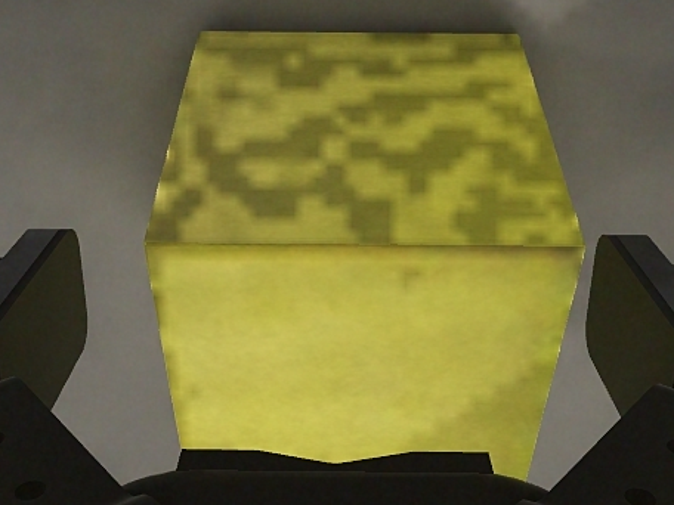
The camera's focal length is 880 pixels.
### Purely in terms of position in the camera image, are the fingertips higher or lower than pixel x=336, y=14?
Lower

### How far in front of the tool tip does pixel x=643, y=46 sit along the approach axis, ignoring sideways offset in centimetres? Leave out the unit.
2.2

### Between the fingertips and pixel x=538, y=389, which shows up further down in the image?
Pixel x=538, y=389

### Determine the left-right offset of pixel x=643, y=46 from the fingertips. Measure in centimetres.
right: 5.5

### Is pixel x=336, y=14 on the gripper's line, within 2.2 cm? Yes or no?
No

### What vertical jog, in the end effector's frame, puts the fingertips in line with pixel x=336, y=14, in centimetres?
up: 4.0

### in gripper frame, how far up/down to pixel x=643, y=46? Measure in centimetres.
up: 3.4

